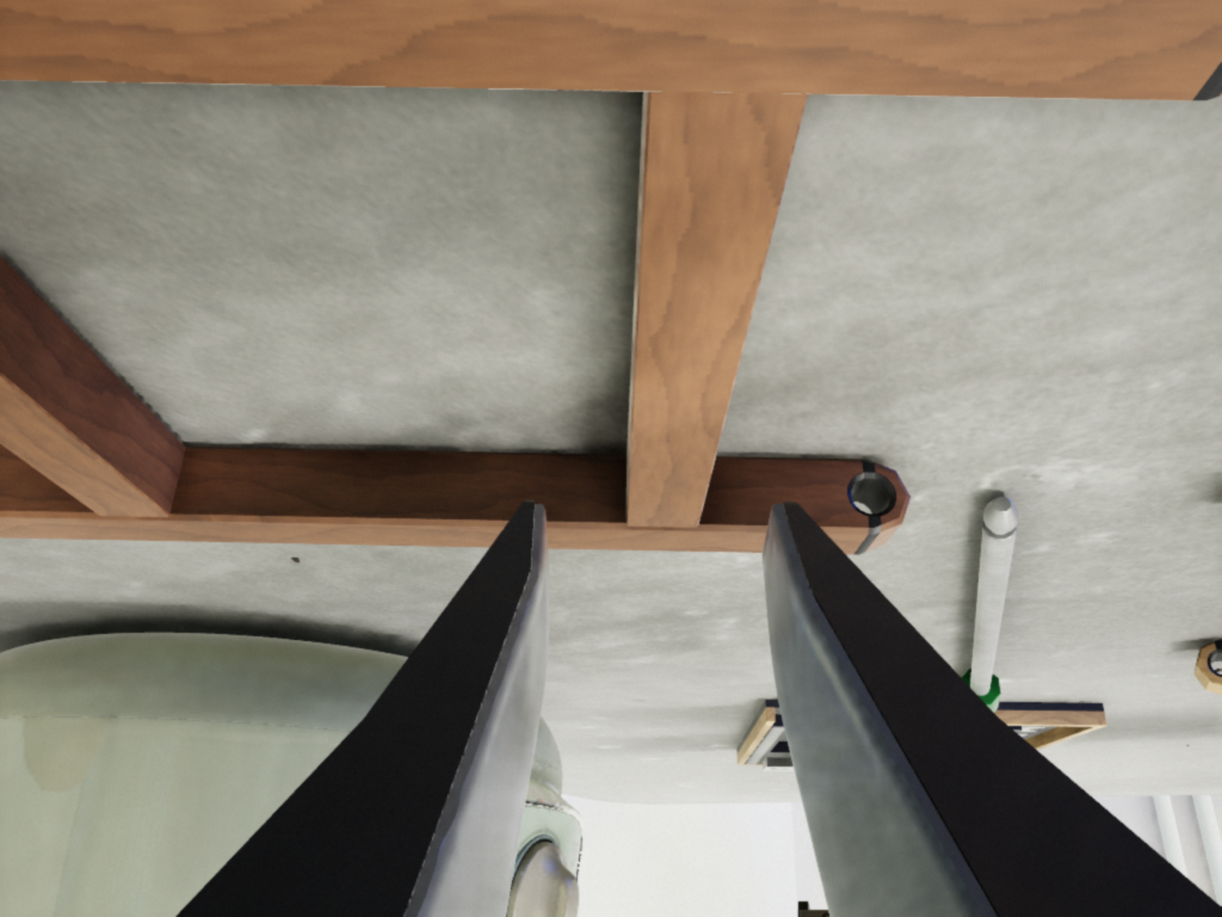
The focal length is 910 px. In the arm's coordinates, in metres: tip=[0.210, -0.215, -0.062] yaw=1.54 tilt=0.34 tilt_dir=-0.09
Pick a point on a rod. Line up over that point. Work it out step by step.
Rod: pixel (1007, 515)
Spot straight below the gripper: (658, 361)
Error right in the image ≈ 0.078 m
Error up in the image ≈ -0.077 m
Image right, in the arm's axes = (cos(yaw), sin(yaw)) = (cos(1.54), sin(1.54)) = (0.031, 1.000)
Image up, in the arm's axes = (-sin(yaw), cos(yaw)) = (-1.000, 0.031)
Move = error right × image right + error up × image up = 0.078 × (0.031, 1.000) + (-0.077) × (-1.000, 0.031) = (0.079, 0.076) m
New position = tip + move = (0.210, -0.215) + (0.079, 0.076) = (0.289, -0.139) m
Length of the move = √(0.079² + 0.076²) = 0.110 m
Already lined up (within 0.02 m)? 0.110 ≥ 0.02, so no
